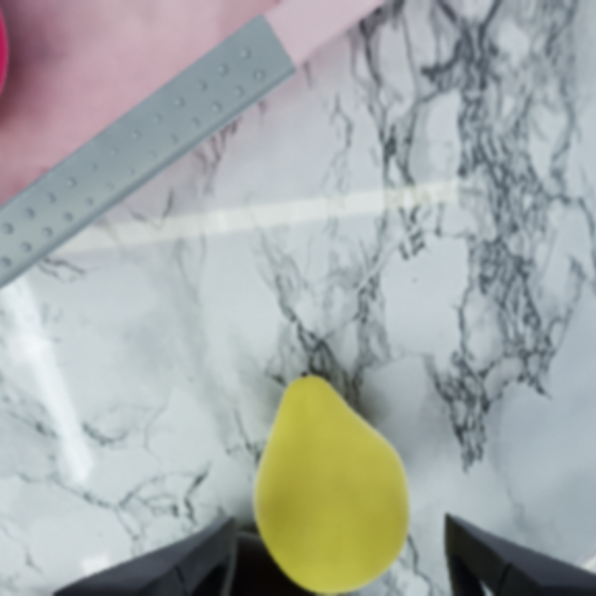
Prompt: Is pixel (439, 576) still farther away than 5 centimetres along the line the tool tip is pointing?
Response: Yes.

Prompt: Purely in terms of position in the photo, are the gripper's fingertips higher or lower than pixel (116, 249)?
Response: Lower.

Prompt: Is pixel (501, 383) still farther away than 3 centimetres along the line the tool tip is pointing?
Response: Yes.

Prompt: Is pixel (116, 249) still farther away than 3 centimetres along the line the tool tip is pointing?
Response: No.

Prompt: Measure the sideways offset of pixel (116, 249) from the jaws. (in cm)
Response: Left: 8.9 centimetres.

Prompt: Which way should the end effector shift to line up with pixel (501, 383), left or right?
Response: Right.

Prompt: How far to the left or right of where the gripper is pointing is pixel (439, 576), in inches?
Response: Right: 2.3 inches.

